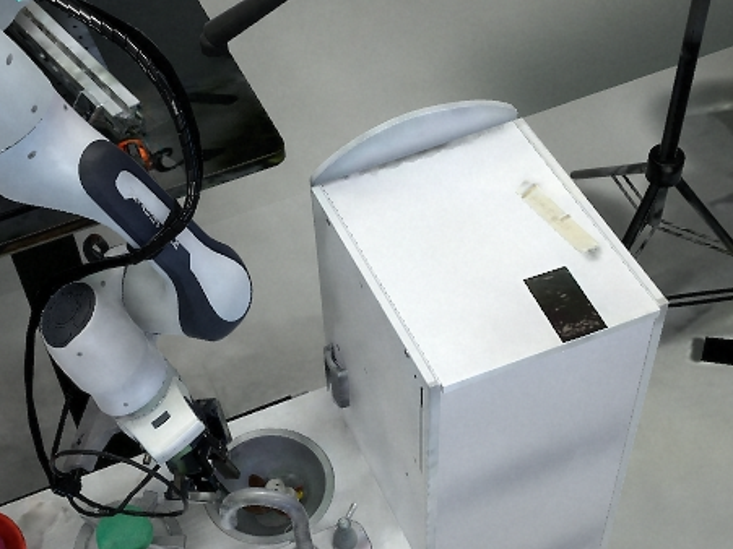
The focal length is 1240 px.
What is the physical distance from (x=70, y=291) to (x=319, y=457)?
0.45 meters

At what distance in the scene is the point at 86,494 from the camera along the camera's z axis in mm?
1533

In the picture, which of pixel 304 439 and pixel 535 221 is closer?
pixel 535 221

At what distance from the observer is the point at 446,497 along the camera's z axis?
4.365 ft

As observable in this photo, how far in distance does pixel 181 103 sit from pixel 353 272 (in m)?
0.25

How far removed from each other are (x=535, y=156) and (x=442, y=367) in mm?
304

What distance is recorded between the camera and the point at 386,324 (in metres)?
1.23

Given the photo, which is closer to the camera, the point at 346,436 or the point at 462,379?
the point at 462,379

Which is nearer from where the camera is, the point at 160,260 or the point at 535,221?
the point at 160,260

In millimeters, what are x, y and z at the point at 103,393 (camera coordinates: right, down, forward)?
(-272, 123, 1271)

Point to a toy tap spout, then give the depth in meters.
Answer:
(288, 505), 1.343 meters

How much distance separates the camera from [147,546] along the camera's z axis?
1.44 metres

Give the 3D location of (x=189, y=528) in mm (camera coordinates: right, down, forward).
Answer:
(-215, 309, 1499)

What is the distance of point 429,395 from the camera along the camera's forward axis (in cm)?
116.7

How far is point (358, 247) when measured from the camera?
127.5 cm

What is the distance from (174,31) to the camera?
5.342ft

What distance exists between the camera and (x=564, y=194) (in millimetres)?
1315

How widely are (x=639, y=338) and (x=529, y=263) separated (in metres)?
0.13
